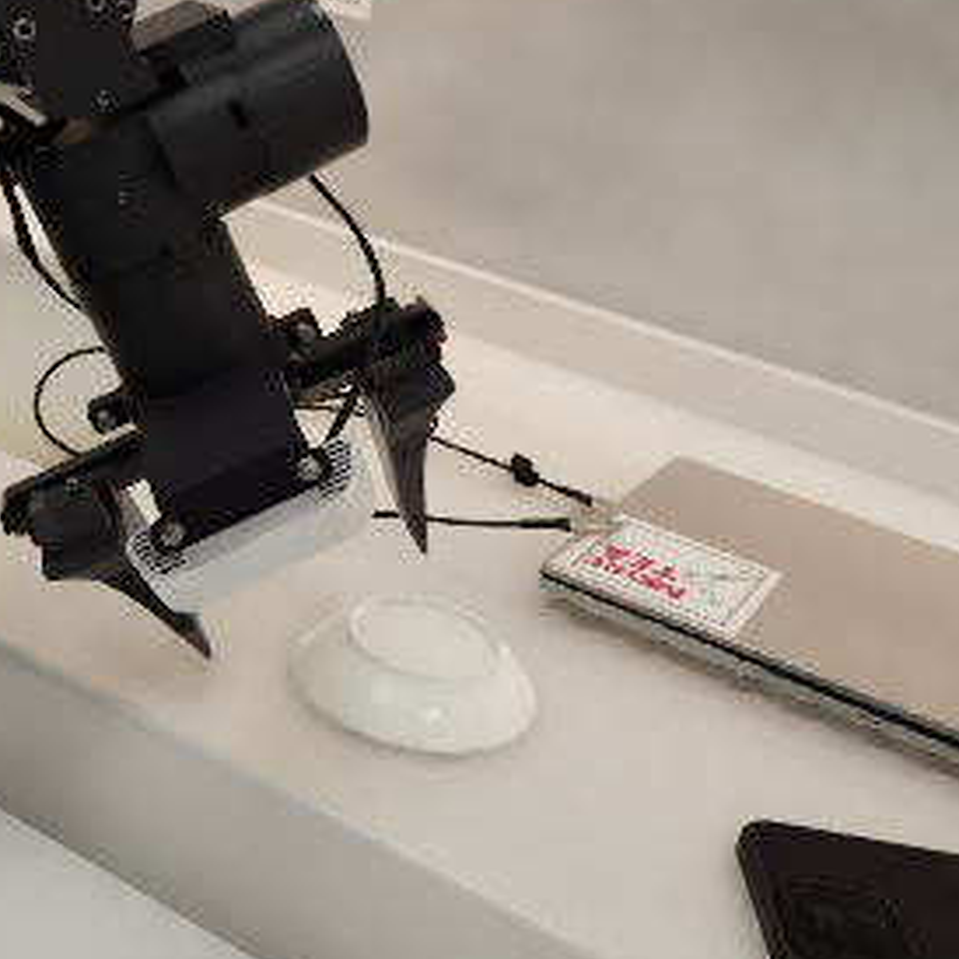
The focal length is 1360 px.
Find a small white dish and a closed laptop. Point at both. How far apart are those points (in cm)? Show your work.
Small white dish: pixel (369, 691), depth ≈ 51.6 cm
Closed laptop: pixel (719, 554), depth ≈ 69.4 cm
Offset in the image plane ≈ 16.9 cm
Depth offset = 69.4 - 51.6 = 17.8 cm
Straight-line distance = √(offset in the image plane² + depth offset²) = √(16.9² + 17.8²) = 24.5 cm
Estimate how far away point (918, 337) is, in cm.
93.8
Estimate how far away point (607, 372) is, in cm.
103.1
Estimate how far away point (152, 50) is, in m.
0.44
